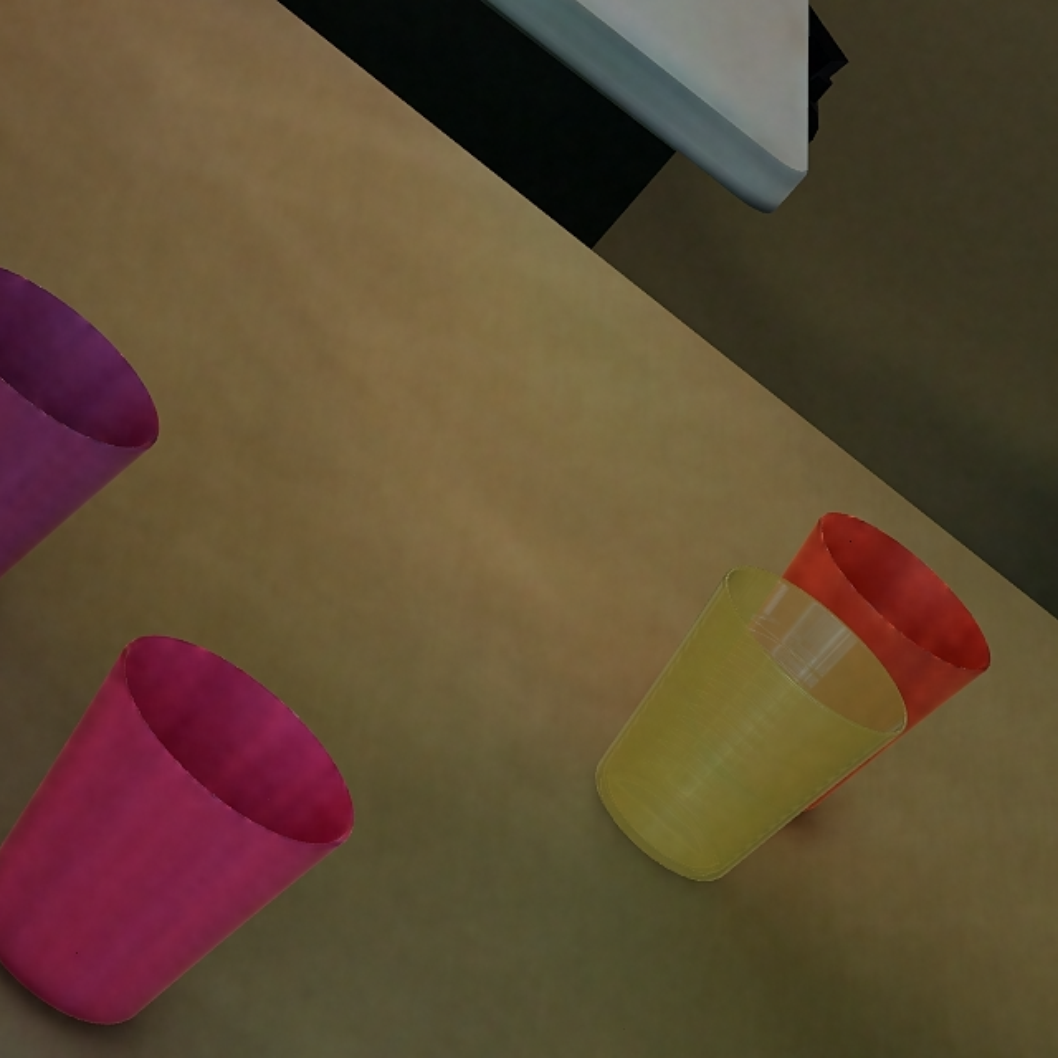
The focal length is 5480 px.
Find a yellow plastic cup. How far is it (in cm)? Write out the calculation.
Location: (718, 756)
Edges: (629, 838), (843, 623)
Size in the image = √((843 − 629)² + (838 − 623)²) = 303 px
Real size ≈ 10.4 cm
Depth = focal length × real size / size in the image = 5480 × 10.4 / 303 = 188.1 cm
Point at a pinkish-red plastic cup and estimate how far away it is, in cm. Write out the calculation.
Location: (134, 817)
Edges: (8, 970), (279, 699)
Size in the image = √((279 − 8)² + (970 − 699)²) = 383 px
Real size ≈ 10.4 cm
Depth = focal length × real size / size in the image = 5480 × 10.4 / 383 = 148.8 cm
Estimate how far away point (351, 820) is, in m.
1.432
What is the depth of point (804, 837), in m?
1.868
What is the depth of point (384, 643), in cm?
175.6
